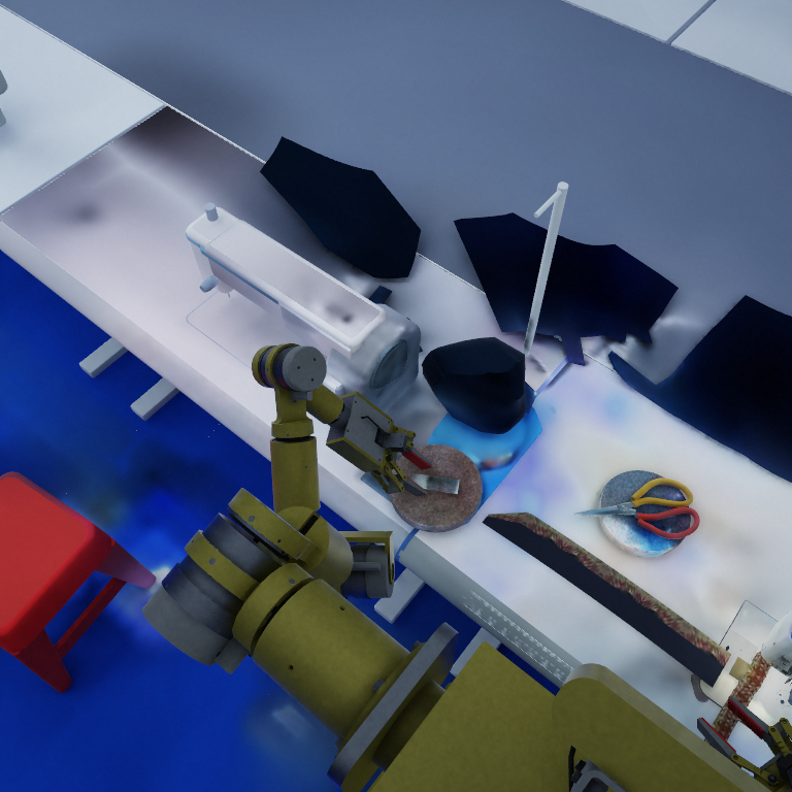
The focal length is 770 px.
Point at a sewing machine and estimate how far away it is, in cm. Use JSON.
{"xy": [390, 364], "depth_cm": 130.7}
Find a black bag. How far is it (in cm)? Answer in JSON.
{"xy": [492, 365], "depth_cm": 127.5}
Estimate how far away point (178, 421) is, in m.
2.305
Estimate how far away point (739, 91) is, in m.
1.940
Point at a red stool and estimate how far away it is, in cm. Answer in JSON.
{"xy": [41, 540], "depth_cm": 172.6}
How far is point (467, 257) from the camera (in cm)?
164.9
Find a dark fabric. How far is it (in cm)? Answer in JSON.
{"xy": [371, 238], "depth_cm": 160.9}
